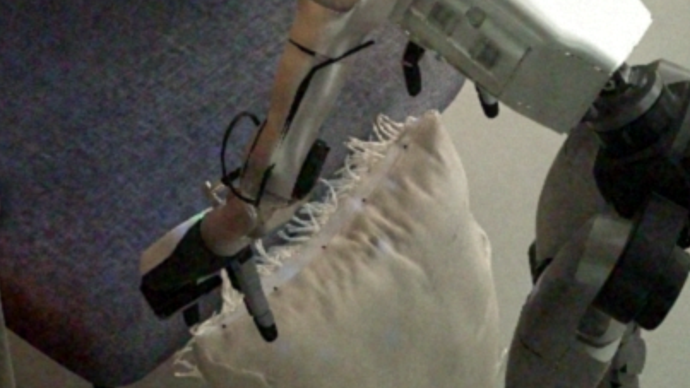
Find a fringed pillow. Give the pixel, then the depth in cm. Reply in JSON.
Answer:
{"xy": [415, 354], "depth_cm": 429.5}

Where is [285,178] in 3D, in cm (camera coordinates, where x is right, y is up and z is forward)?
(-5.7, 1.5, 372.7)

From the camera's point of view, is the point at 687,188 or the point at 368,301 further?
the point at 368,301

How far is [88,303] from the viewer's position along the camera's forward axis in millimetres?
4149

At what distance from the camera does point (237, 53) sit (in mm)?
4392

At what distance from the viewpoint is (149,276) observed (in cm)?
404.2

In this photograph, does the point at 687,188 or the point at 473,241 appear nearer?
the point at 687,188

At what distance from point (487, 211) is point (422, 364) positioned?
0.540 m

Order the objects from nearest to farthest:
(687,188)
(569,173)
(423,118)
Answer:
(687,188) → (569,173) → (423,118)

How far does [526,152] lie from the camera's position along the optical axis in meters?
4.879

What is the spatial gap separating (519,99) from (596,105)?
86 mm

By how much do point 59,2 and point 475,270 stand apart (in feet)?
1.881

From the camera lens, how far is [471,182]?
4.847 metres

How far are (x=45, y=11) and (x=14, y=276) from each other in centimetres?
40.3

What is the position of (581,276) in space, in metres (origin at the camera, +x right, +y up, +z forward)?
(0.230, -0.080, 3.788)

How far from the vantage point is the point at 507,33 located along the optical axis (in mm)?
3740

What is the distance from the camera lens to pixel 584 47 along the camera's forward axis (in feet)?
12.284

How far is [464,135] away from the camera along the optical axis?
16.099ft
